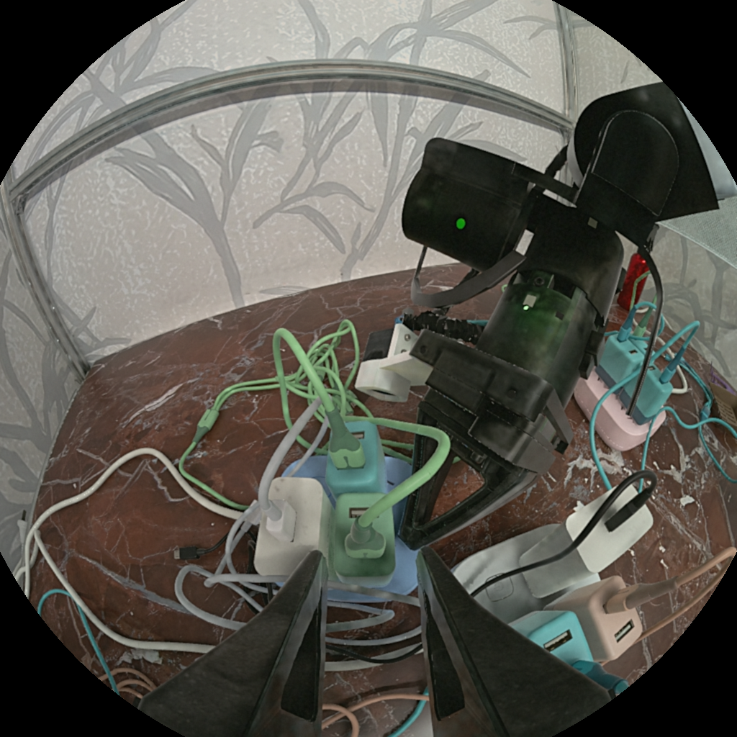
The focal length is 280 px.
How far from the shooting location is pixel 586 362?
10.3 cm

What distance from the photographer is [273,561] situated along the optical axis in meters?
0.09

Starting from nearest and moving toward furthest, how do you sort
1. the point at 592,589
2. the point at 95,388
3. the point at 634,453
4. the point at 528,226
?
the point at 592,589, the point at 528,226, the point at 634,453, the point at 95,388

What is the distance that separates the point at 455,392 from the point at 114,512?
313mm

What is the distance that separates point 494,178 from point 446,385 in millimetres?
107

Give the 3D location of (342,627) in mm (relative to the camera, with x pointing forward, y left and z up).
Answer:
(70, 9, -91)

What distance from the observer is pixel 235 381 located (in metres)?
0.30

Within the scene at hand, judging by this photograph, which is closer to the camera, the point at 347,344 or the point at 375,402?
the point at 375,402

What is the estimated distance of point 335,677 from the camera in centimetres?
9.5

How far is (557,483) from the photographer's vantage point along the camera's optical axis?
0.18 meters

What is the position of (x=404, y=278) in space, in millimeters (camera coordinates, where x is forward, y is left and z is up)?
(477, -64, 157)

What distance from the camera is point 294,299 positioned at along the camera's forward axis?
1.455ft

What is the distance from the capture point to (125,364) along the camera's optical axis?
348 millimetres

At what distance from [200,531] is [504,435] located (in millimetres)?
223

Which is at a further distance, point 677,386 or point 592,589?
point 677,386

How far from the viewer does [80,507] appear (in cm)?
16.3

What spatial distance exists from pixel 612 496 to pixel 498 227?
124mm
